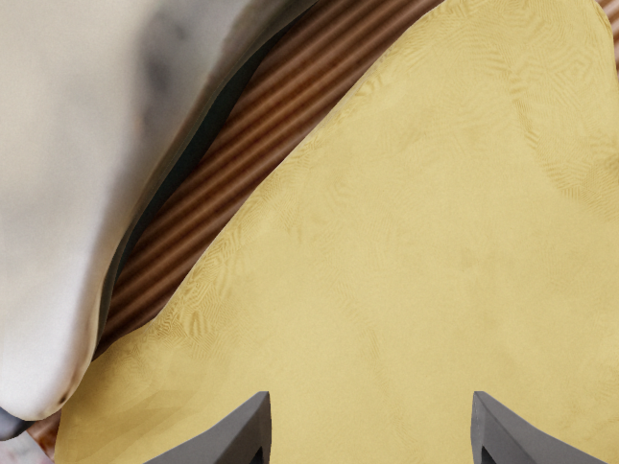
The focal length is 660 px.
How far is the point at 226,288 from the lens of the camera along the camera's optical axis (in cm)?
26.1

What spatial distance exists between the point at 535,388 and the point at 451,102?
0.116 m

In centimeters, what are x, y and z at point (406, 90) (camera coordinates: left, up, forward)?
(-3.7, 5.4, 25.1)

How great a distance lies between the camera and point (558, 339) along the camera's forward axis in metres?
0.251

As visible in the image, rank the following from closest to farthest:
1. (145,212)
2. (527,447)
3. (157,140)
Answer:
(527,447) → (157,140) → (145,212)

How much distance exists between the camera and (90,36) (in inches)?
8.75

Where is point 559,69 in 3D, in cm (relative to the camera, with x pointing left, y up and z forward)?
(-9.6, 6.2, 24.8)

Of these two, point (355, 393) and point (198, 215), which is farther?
point (198, 215)

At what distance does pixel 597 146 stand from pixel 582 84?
24 millimetres

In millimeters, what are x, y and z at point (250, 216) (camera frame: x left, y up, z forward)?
(23, 6, 262)

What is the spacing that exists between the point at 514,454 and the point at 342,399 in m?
0.139

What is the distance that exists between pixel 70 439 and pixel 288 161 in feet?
0.453

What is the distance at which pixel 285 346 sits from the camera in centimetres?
26.1

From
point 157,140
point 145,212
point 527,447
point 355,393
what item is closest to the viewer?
point 527,447

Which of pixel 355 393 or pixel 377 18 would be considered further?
pixel 377 18

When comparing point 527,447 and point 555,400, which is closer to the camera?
point 527,447

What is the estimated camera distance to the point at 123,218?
239 millimetres

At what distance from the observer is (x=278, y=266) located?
261mm

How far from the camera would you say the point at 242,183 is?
0.294m

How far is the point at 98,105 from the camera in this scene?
0.227 metres

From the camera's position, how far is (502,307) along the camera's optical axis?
0.252 metres

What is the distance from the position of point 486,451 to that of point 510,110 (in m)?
0.144

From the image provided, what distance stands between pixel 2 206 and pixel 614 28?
0.830 ft
